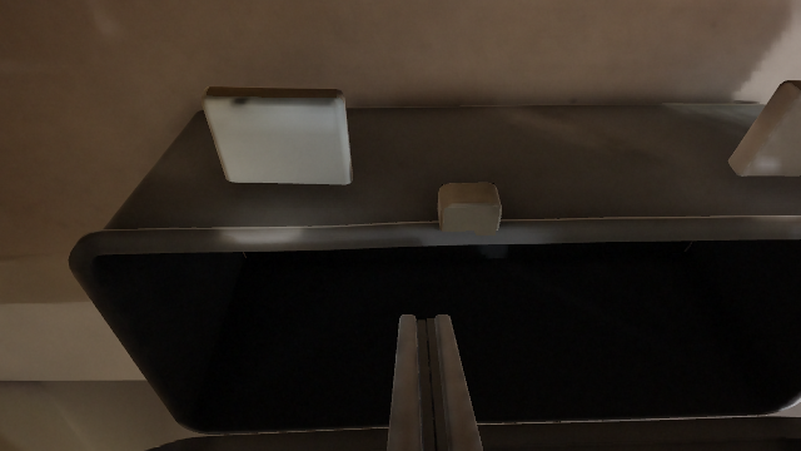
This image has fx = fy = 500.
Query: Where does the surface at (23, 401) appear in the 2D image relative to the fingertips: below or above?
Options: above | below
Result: below
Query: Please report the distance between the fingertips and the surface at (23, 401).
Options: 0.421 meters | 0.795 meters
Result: 0.421 meters
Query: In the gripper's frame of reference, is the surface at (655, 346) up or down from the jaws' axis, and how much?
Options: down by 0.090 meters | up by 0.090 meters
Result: down by 0.090 meters
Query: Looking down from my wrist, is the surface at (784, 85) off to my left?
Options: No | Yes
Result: No
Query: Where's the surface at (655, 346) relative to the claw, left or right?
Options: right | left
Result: right
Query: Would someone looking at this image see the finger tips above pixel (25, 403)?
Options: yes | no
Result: yes
